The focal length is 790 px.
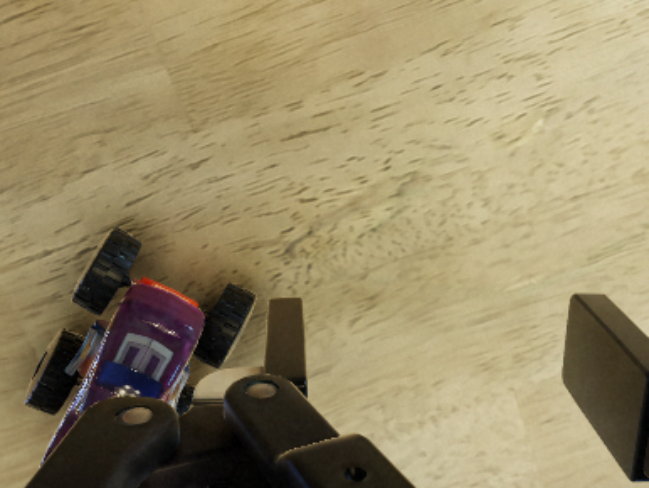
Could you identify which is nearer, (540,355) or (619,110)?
(619,110)

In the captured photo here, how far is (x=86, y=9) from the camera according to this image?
0.238m

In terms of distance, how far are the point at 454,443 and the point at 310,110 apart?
137 mm

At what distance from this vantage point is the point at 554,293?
277 millimetres

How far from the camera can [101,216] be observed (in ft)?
0.855

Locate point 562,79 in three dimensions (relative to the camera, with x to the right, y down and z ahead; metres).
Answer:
(0.075, -0.052, 0.251)

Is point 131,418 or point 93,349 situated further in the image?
point 93,349

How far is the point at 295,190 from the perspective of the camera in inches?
10.24

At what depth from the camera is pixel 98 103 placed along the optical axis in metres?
0.248

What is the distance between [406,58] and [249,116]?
0.172ft

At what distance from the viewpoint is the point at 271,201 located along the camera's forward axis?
261mm

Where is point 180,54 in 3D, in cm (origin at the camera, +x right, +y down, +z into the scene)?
(-4.4, -5.8, 24.3)

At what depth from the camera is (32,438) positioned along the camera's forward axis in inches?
11.38

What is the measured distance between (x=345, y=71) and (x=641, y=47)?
9.3cm

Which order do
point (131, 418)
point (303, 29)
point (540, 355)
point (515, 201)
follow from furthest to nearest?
1. point (540, 355)
2. point (515, 201)
3. point (303, 29)
4. point (131, 418)

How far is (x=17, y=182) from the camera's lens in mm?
255

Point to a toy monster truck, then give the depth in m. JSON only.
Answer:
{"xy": [162, 354], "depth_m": 0.230}

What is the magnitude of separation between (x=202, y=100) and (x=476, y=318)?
0.121 m
